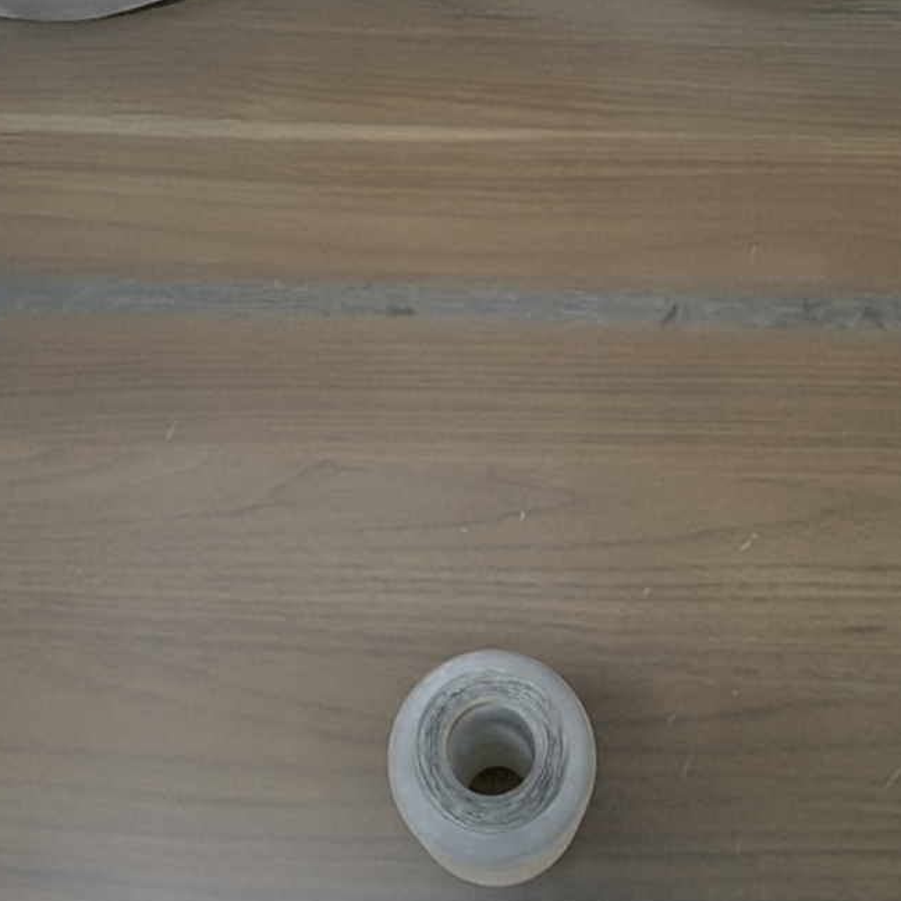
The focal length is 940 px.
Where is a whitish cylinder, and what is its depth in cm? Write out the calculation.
Position in the image: (508, 833)
Edge pixels: (414, 685), (572, 842)
Size in pixels = sqrt((572 - 414)**2 + (842 - 685)**2) = 223 px
True size ~ 5.0 cm
Depth = focal length * true size / size in pixels = 940 * 5.0 / 223 = 21.1 cm
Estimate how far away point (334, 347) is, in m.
0.387
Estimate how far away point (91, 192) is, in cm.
43.0
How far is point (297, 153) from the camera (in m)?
0.439
